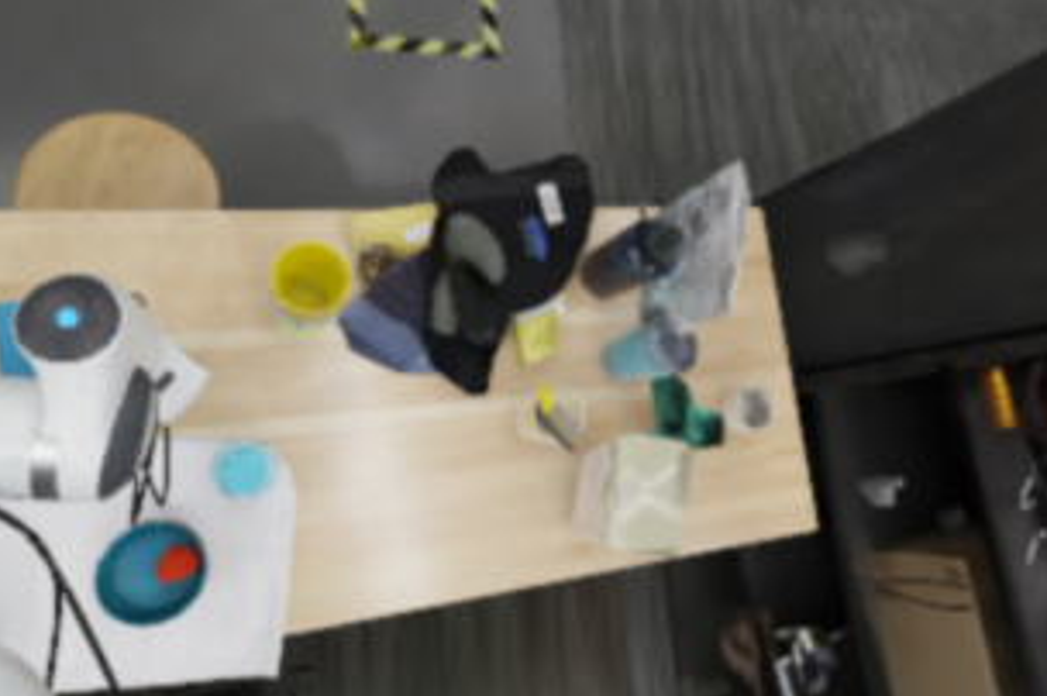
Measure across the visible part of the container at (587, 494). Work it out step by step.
Real size ≈ 14.0 cm
Opposite edges: (585, 540), (599, 444)
Apparent size = √((599 - 585)² + (540 - 444)²) = 97 px
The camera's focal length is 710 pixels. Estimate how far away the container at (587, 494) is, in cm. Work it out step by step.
Distance = focal length × real size / apparent size = 710 × 14.0 / 97 = 102.5 cm
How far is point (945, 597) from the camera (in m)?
1.391
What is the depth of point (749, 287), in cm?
130.0
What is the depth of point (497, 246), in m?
1.103
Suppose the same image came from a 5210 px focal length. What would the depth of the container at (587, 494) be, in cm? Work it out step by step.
Distance = focal length × real size / apparent size = 5210 × 14.0 / 97 = 752.0 cm
